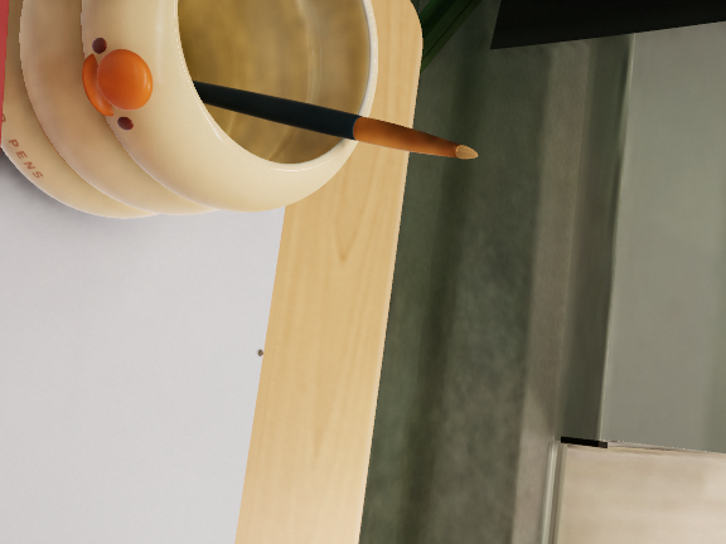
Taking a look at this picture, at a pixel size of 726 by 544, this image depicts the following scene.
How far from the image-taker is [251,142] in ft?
1.24

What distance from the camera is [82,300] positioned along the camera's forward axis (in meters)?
0.38

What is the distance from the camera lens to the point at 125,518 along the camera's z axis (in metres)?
0.39

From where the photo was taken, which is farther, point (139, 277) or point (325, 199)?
point (325, 199)

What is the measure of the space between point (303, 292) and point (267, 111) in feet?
0.54

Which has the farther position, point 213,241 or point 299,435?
point 299,435

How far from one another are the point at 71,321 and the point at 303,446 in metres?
0.15

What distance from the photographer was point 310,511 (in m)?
0.49

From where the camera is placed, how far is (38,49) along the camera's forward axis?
306 mm

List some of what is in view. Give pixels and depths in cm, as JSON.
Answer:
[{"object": "brush", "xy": [285, 113], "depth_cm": 33.2}]

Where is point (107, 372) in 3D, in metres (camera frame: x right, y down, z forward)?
(-0.093, 0.037, 0.382)

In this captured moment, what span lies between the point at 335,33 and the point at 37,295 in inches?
5.40

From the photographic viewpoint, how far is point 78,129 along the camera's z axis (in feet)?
1.01

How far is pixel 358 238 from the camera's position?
51.4 cm

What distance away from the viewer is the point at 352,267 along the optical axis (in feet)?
1.68

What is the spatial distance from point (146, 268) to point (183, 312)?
24 mm

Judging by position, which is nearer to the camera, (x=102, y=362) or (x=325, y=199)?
(x=102, y=362)

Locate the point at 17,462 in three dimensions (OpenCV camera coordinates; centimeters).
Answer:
(-11.7, 6.5, 35.6)
